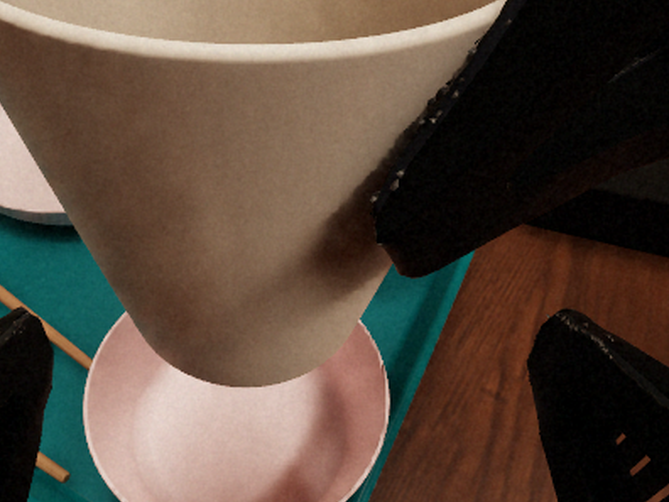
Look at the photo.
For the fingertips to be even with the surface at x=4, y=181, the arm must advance 229 millimetres.
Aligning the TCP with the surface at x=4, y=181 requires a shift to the left.
